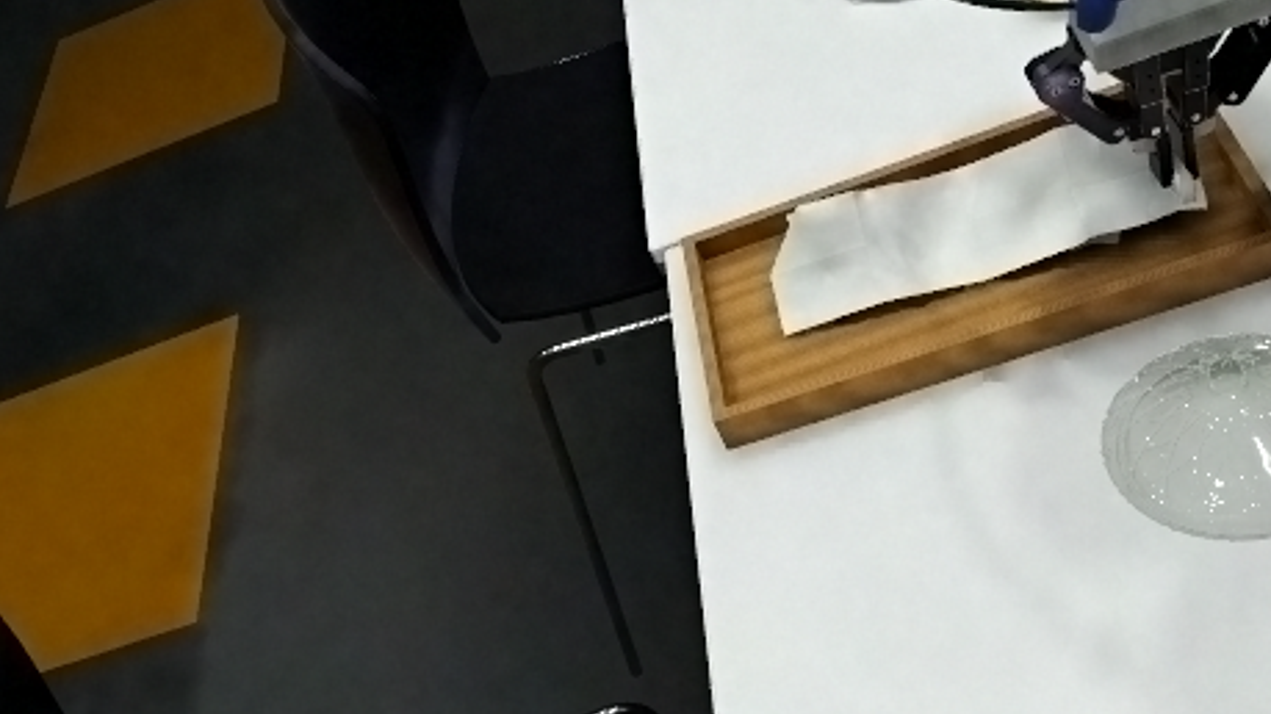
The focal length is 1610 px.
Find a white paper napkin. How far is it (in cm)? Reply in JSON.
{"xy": [1031, 217], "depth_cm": 88.4}
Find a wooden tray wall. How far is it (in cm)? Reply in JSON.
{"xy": [1192, 269], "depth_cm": 82.0}
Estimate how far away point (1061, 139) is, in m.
0.89
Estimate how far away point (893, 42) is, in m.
1.09
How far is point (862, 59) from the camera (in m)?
1.10
